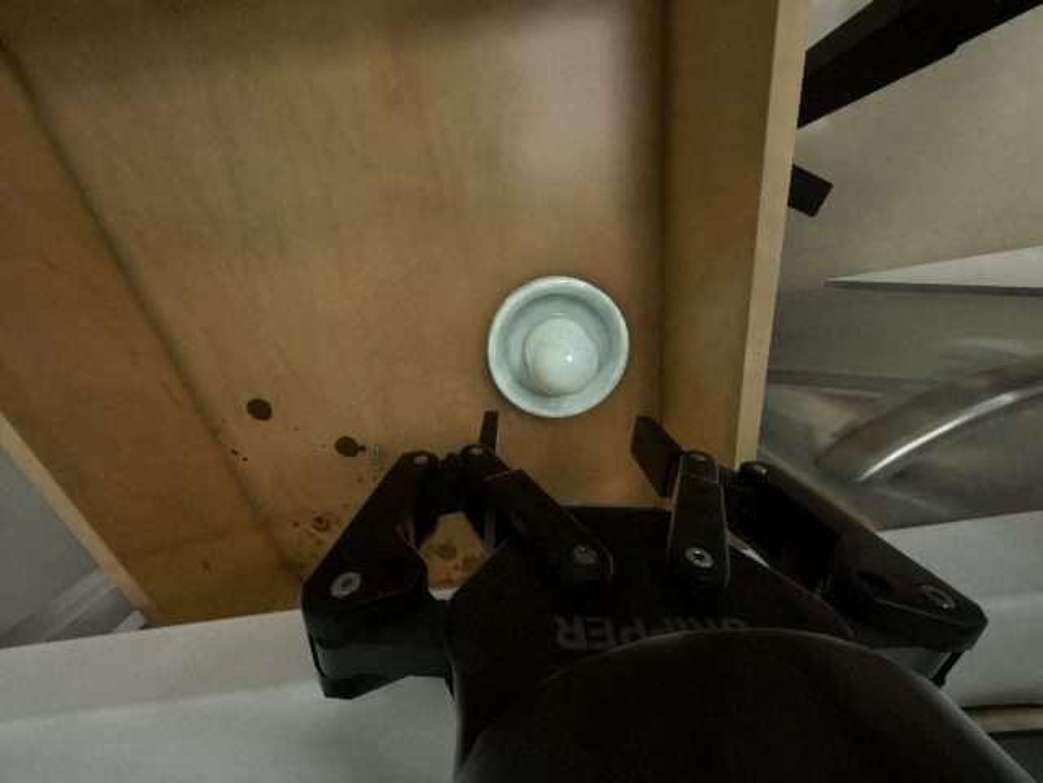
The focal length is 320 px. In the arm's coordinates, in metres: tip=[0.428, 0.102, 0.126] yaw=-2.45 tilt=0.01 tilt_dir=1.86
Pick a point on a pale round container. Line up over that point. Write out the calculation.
Pale round container: at (577, 361)
Where the gripper would land: (555, 394)
Offset right in the image ~ 0.010 m
Offset up in the image ~ 0.027 m
Image right, in the arm's axes = (cos(yaw), sin(yaw)) = (cos(-2.45), sin(-2.45)) = (-0.770, -0.638)
Image up, in the arm's axes = (-sin(yaw), cos(yaw)) = (0.638, -0.770)
Move = offset right * image right + offset up * image up = 0.010 * (-0.770, -0.638) + 0.027 * (0.638, -0.770) = (0.010, -0.027) m
New position = tip + move = (0.428, 0.102) + (0.010, -0.027) = (0.438, 0.075) m
Length of the move = sqrt(0.010**2 + (-0.027)**2) = 0.029 m
Lined up before moving (within 0.02 m)? 0.029 >= 0.02, so no
